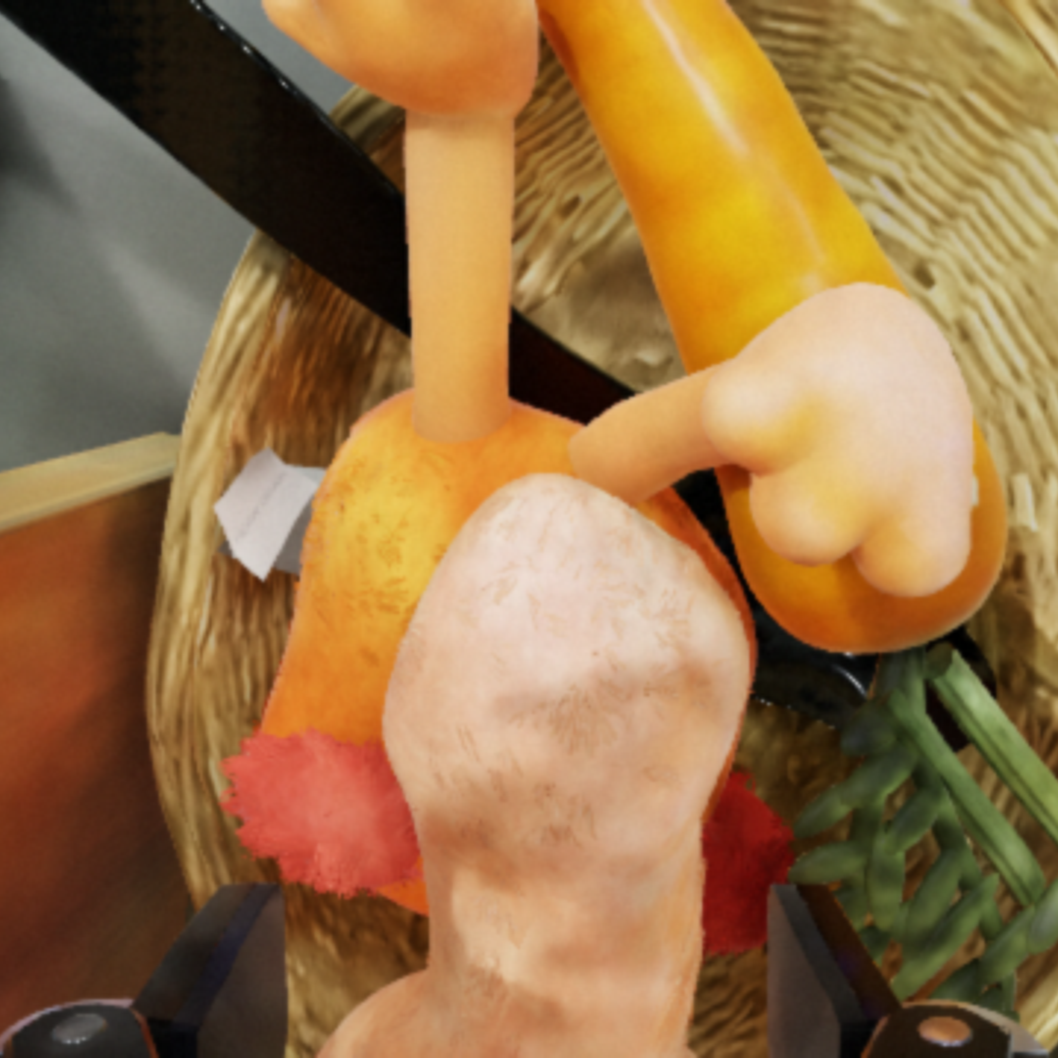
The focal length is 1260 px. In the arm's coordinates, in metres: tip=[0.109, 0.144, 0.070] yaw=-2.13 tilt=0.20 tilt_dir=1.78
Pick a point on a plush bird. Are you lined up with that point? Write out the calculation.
Plush bird: pixel (592, 806)
Going straight down, the gripper lands at: (541, 914)
Gap right in the picture ≈ 0.007 m
Gap up in the picture ≈ 0.016 m
Picture right, in the arm's axes = (cos(yaw), sin(yaw)) = (cos(-2.13), sin(-2.13)) = (-0.531, -0.848)
Picture up, in the arm's axes = (-sin(yaw), cos(yaw)) = (0.848, -0.531)
Move = gap right × picture right + gap up × picture up = 0.007 × (-0.531, -0.848) + 0.016 × (0.848, -0.531) = (0.010, -0.014) m
Target = tip + move = (0.109, 0.144) + (0.010, -0.014) = (0.119, 0.130) m
Length of the move = √(0.010² + (-0.014)²) = 0.017 m
Lined up (within 0.02 m)? 0.017 < 0.02, so yes
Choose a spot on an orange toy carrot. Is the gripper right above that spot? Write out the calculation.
Orange toy carrot: pixel (789, 589)
Going straight down, the gripper lands at: (541, 914)
Gap right in the picture ≈ 0.032 m
Gap up in the picture ≈ 0.040 m
Picture right, in the arm's axes = (cos(yaw), sin(yaw)) = (cos(-2.13), sin(-2.13)) = (-0.531, -0.848)
Picture up, in the arm's axes = (-sin(yaw), cos(yaw)) = (0.848, -0.531)
Move = gap right × picture right + gap up × picture up = 0.032 × (-0.531, -0.848) + 0.040 × (0.848, -0.531) = (0.017, -0.048) m
Target = tip + move = (0.109, 0.144) + (0.017, -0.048) = (0.126, 0.096) m
Length of the move = √(0.017² + (-0.048)²) = 0.051 m
Lined up (within 0.02 m)? 0.051 ≥ 0.02, so no
